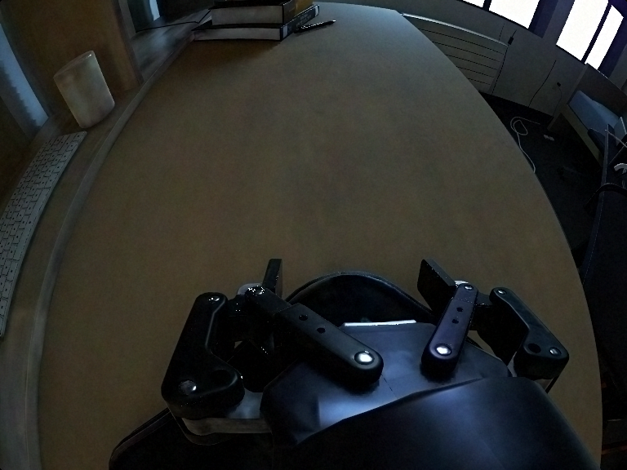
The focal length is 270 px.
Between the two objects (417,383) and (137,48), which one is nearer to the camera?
(417,383)

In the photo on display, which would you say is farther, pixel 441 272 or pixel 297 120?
pixel 297 120

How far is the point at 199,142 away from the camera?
0.26m

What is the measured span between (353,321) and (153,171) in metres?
0.24

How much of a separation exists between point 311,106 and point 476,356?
0.997 feet

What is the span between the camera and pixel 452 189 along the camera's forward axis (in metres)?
0.24

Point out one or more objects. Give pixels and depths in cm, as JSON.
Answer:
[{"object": "book", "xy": [209, 31], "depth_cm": 41.7}, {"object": "white cylinder", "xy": [90, 95], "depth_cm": 23.0}, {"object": "white keyboard", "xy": [51, 153], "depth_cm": 23.0}]

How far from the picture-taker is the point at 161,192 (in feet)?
0.74

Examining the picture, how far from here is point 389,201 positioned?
0.752ft

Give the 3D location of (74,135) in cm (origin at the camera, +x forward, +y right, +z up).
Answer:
(24.7, -32.5, 13.5)

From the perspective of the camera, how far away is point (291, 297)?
14.4 cm

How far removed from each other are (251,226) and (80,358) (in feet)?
0.62

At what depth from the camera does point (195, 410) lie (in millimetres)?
57

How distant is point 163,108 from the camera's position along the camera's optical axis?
30.0 centimetres

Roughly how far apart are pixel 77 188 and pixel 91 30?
0.803 ft

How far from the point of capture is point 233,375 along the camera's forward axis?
0.07 meters

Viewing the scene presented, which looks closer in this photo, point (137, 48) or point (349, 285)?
point (349, 285)

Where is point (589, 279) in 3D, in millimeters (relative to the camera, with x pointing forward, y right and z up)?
(200, 336, -54)
